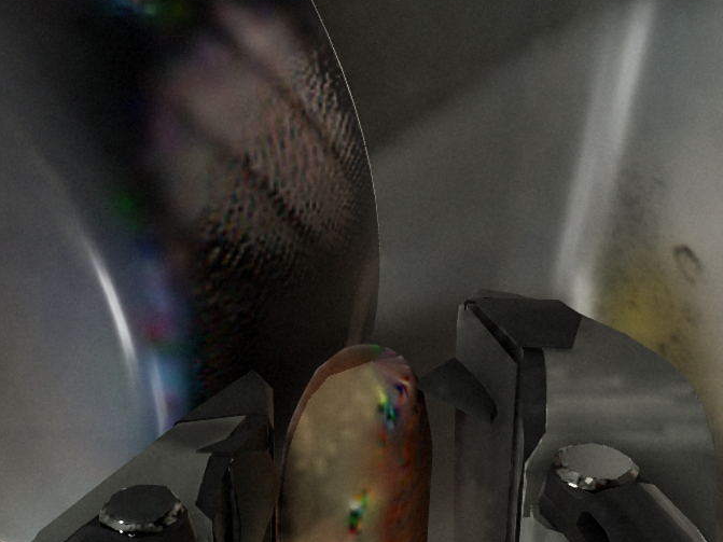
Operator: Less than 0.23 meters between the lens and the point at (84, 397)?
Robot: Yep.
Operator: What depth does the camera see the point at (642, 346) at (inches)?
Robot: It's roughly 3.7 inches from the lens.
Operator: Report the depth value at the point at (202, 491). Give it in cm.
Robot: Roughly 9.7 centimeters.
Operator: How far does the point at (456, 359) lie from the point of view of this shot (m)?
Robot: About 0.109 meters from the camera.
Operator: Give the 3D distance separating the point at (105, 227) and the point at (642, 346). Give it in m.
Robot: approx 0.071 meters
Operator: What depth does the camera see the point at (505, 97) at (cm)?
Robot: Estimated at 29.0 centimeters.
